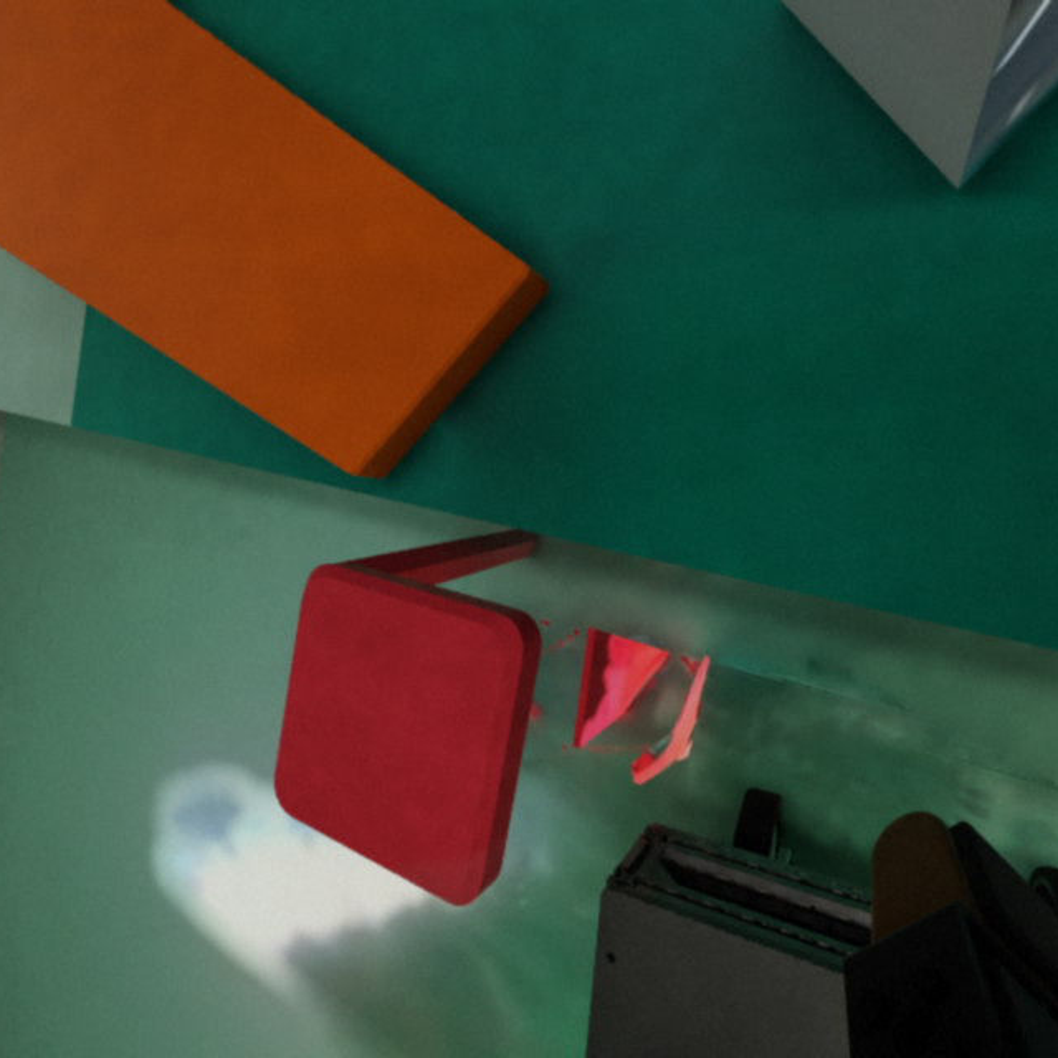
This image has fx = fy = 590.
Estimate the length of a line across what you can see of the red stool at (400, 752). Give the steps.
Physical size ~ 34.2 cm
Edge pixels: (383, 867), (433, 543)
Size in pixels = sqrt((433 - 383)**2 + (867 - 543)**2) = 328 px
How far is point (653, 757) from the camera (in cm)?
70.5
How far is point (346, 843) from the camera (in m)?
0.546
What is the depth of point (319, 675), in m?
0.560
